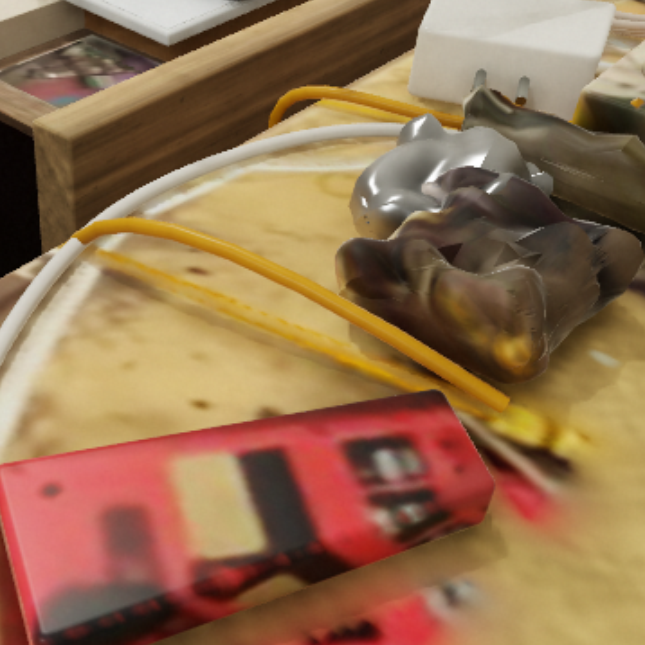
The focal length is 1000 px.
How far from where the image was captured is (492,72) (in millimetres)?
400

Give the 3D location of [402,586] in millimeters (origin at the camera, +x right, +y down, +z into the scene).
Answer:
(17, 57, 218)

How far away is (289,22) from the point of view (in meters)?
0.446

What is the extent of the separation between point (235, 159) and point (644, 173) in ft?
0.431

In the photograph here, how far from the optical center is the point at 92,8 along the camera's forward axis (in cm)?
44.1

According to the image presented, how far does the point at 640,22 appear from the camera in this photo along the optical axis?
472mm

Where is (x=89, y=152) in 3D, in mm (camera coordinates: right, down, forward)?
(-84, -61, 358)

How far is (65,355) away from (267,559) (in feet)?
0.311

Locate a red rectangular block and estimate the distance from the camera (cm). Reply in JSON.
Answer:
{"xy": [299, 525], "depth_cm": 20.9}

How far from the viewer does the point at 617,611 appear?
8.70 inches

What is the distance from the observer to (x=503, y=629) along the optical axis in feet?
0.698

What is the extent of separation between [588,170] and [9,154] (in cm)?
20.6

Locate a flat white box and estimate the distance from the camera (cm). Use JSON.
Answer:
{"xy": [170, 22], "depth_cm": 42.7}

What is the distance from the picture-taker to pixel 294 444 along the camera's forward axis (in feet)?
0.749

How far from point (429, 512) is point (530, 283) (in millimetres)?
71

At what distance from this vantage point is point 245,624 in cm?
20.4
